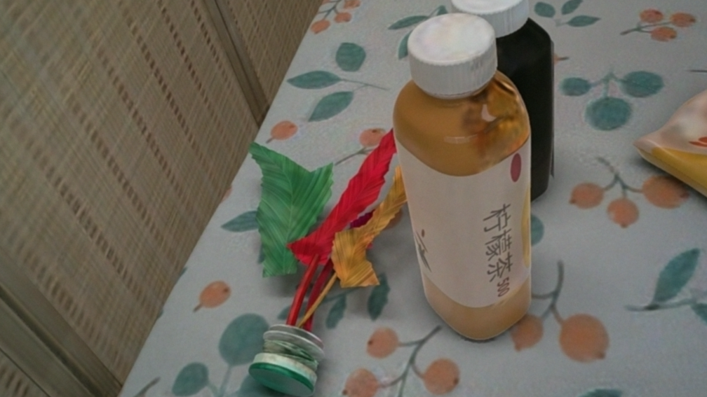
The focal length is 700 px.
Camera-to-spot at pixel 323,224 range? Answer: 446 mm
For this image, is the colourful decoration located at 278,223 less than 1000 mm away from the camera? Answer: yes
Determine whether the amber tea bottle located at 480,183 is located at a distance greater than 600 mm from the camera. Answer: no
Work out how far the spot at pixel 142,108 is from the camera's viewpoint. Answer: 701 mm
